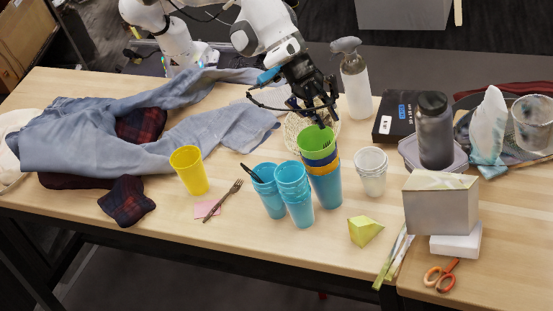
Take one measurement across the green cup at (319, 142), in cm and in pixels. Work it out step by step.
True size: about 9.5 cm
Edges: (296, 142), (335, 142)
Apparent size = 335 - 296 = 39 px
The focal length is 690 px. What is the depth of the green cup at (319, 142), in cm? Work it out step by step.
Depth = focal length * true size / apparent size = 690 * 9.5 / 39 = 168.1 cm
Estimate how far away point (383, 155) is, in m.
1.691
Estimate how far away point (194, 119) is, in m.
2.079
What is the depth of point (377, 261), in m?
1.610
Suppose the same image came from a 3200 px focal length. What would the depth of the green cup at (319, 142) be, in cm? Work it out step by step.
Depth = focal length * true size / apparent size = 3200 * 9.5 / 39 = 779.5 cm
